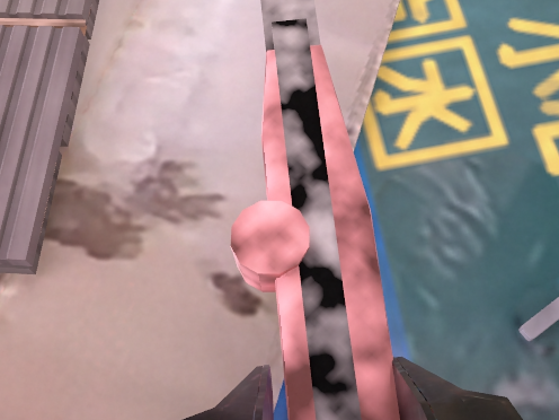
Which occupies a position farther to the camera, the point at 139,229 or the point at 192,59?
the point at 192,59

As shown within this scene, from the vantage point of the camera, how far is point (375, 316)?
0.130 meters

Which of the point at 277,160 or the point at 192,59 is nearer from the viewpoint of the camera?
the point at 277,160

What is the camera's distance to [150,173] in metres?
0.252

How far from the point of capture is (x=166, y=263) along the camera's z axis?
0.778ft

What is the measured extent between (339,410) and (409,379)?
0.016 m

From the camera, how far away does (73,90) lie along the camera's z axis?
0.261 m

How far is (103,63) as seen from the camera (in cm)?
27.2

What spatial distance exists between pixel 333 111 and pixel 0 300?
5.77 inches

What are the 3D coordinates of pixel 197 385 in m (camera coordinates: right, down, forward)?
(-0.026, 0.056, 0.220)

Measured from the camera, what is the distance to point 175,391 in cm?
22.0

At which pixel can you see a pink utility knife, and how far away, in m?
(313, 274), 0.134 m

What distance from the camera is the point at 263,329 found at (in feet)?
0.742

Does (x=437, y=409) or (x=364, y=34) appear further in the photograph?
(x=364, y=34)

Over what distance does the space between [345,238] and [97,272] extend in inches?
4.99

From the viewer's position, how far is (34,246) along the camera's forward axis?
23.3 centimetres

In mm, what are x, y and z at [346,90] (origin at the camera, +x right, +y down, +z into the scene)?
(25, -45, 261)

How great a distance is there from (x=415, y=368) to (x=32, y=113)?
0.598ft
